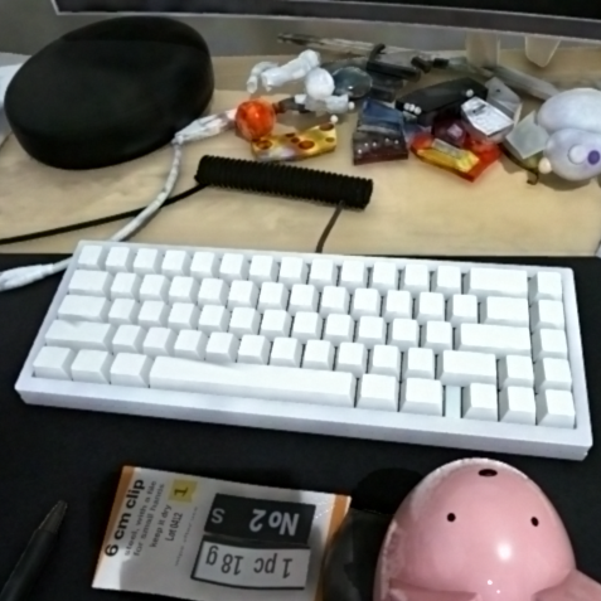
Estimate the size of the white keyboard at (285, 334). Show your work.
Physical span ≈ 31.3 cm
Edge pixels: (47, 310), (583, 365)
Span in the image = √((583 - 47)² + (365 - 310)²) = 539 px
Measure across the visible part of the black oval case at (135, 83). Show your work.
Physical span ≈ 19.0 cm
Edge pixels: (10, 125), (211, 58)
Span in the image = √((211 - 10)² + (125 - 58)²) = 212 px
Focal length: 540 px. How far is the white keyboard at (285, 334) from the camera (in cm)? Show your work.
Depth = focal length · physical span / span in the image = 540 · 31.3 / 539 = 31.4 cm
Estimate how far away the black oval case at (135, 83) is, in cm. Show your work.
Depth = focal length · physical span / span in the image = 540 · 19.0 / 212 = 48.4 cm
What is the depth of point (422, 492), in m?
0.188
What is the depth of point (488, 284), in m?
0.316
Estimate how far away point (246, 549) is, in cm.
25.9
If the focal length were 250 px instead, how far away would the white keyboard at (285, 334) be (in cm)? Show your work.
Depth = focal length · physical span / span in the image = 250 · 31.3 / 539 = 14.5 cm
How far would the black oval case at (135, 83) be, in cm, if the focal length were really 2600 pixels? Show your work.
Depth = focal length · physical span / span in the image = 2600 · 19.0 / 212 = 233.0 cm
